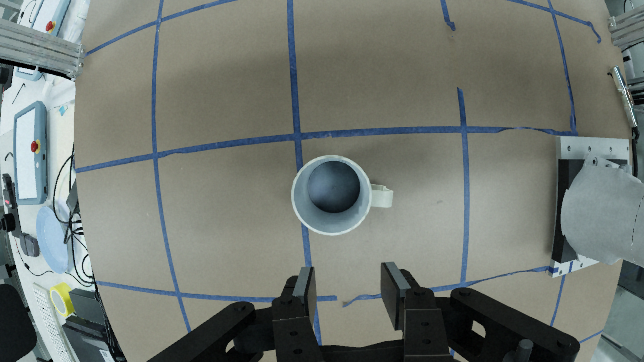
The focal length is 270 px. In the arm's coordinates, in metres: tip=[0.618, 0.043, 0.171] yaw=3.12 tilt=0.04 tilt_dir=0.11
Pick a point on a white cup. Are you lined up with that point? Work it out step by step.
White cup: at (341, 195)
Going straight down, the gripper lands at: (344, 208)
Gap right in the picture: about -0.003 m
Gap up in the picture: about 0.018 m
Picture right, in the arm's axes = (cos(yaw), sin(yaw)) = (cos(3.12), sin(3.12)) = (-1.000, 0.022)
Picture up, in the arm's axes = (-sin(yaw), cos(yaw)) = (-0.022, -1.000)
Move = gap right * picture right + gap up * picture up = -0.003 * (-1.000, 0.022) + 0.018 * (-0.022, -1.000) = (0.003, -0.018) m
New position = tip + move = (0.618, 0.043) + (0.003, -0.018) = (0.621, 0.025) m
Length of the move = sqrt(0.003^2 + (-0.018)^2) = 0.018 m
Lined up (within 0.02 m)? 0.018 < 0.02, so yes
